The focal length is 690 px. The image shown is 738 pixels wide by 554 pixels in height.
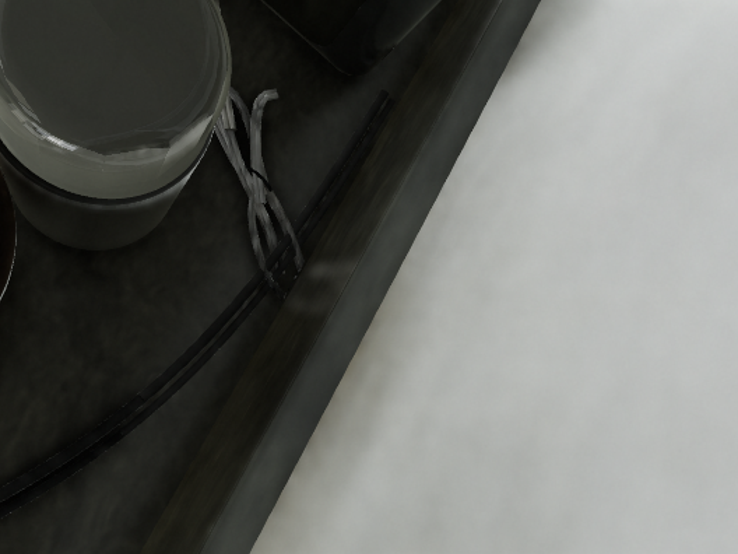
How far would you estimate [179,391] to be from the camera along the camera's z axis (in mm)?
373

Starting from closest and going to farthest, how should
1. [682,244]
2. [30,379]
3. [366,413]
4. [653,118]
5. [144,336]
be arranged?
[682,244] < [653,118] < [366,413] < [30,379] < [144,336]

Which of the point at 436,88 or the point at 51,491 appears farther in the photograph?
the point at 436,88

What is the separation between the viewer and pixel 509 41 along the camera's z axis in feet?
1.20

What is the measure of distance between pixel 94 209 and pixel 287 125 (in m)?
0.19

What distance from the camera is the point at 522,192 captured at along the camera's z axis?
25.4 centimetres

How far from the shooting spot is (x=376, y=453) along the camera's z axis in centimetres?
23.3

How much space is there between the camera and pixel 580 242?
0.655 ft

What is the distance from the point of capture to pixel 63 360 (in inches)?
13.85

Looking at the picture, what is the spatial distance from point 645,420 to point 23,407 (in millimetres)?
308

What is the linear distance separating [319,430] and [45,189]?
5.63 inches

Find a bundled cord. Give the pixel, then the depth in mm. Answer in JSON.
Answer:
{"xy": [260, 182], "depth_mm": 391}

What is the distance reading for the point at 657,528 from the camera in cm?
12.3

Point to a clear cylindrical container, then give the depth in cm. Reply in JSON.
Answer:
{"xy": [60, 221], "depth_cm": 29.1}

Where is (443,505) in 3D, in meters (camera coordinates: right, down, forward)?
(0.020, 0.060, 0.182)

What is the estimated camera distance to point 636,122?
0.696ft

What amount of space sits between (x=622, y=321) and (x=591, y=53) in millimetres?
150

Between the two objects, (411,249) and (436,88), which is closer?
(411,249)

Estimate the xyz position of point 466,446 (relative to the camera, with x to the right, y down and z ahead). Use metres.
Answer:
(0.027, 0.047, 0.189)
